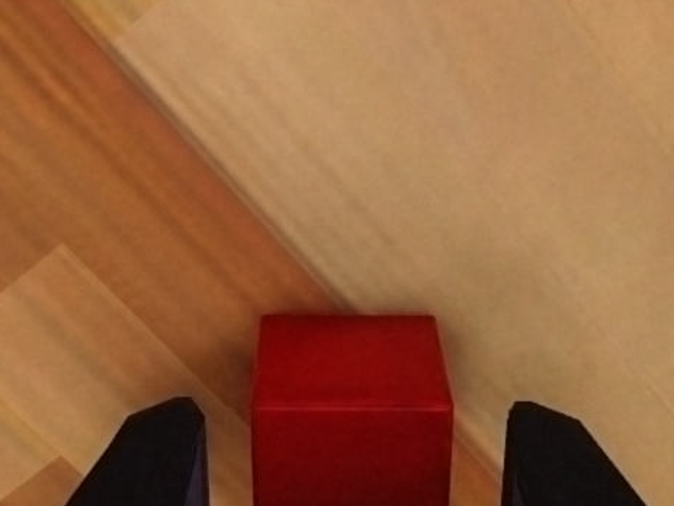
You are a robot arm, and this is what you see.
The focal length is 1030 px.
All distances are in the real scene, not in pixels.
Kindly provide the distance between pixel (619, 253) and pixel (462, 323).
About 1in
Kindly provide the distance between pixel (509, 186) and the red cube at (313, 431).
About 2in
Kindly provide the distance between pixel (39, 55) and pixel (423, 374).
About 3in
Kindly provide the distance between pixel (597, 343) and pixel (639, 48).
About 2in
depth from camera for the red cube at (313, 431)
About 6in
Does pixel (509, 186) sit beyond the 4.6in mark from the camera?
Yep
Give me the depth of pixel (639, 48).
About 6in
